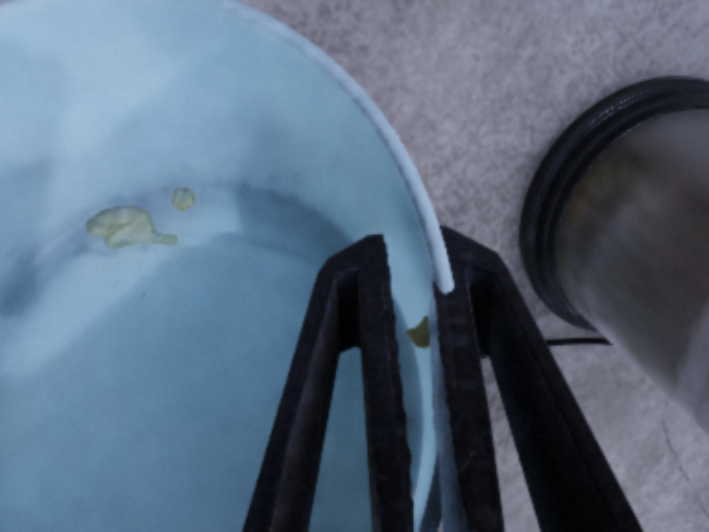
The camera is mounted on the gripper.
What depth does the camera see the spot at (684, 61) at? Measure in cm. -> 76.5 centimetres
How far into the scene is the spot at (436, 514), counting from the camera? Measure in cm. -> 10.4 centimetres
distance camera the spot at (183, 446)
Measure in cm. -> 16.5 centimetres
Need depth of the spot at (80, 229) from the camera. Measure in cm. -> 18.3 centimetres
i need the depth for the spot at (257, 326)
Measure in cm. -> 16.7 centimetres
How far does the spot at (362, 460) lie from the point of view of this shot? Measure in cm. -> 15.5 centimetres
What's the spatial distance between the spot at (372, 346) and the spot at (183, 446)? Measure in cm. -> 7.3 centimetres
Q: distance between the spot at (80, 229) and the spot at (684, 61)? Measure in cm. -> 67.5 centimetres
